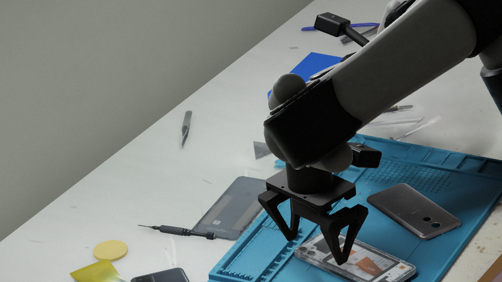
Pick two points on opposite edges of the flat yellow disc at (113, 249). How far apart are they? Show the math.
True size ≈ 5.0 cm
Endpoints: (92, 253), (127, 248)
Size in the image = √((127 - 92)² + (253 - 248)²) = 35 px
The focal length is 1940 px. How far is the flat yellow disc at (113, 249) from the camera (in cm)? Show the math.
Depth = focal length × true size / size in the image = 1940 × 5.0 / 35 = 277.1 cm
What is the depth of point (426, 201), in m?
2.800
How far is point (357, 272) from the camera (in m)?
2.655
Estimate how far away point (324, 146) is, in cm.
198.6
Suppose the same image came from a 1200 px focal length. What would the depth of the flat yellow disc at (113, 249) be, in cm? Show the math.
Depth = focal length × true size / size in the image = 1200 × 5.0 / 35 = 171.4 cm
